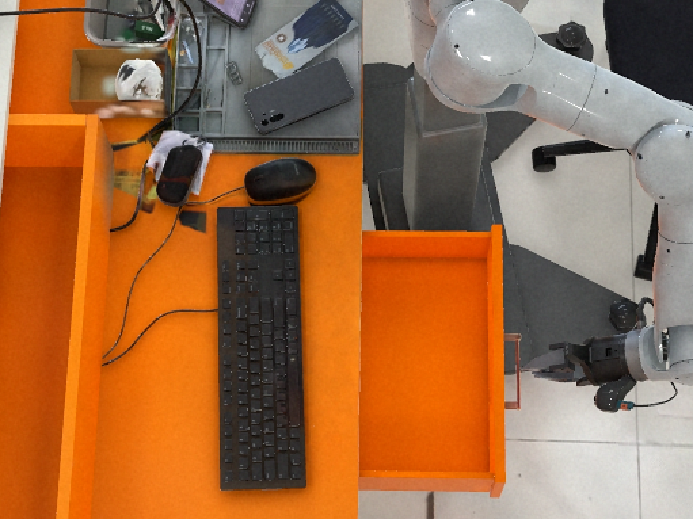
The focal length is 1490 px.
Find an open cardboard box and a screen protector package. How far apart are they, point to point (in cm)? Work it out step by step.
Open cardboard box: at (115, 91), depth ≈ 236.9 cm
Screen protector package: at (311, 30), depth ≈ 241.3 cm
Difference across the image ≈ 32.7 cm
Depth difference = 241.3 − 236.9 = 4.4 cm
Total distance = √(difference across the image² + depth difference²) = √(32.7² + 4.4²) = 33.0 cm
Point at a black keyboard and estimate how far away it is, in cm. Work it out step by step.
Pixel: (251, 308)
Edge pixels: (259, 206), (263, 488)
Size in the image = √((263 − 259)² + (488 − 206)²) = 282 px
Real size ≈ 44.1 cm
Distance from the camera = focal length × real size ÷ size in the image = 1490 × 44.1 ÷ 282 = 233.0 cm
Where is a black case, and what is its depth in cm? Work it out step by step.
Pixel: (174, 174)
Edge pixels: (164, 163), (197, 175)
Size in the image = √((197 − 164)² + (175 − 163)²) = 35 px
Real size ≈ 5.5 cm
Distance from the camera = focal length × real size ÷ size in the image = 1490 × 5.5 ÷ 35 = 234.1 cm
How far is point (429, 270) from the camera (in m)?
2.421
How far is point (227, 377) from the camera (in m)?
2.222
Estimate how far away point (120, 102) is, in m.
2.331
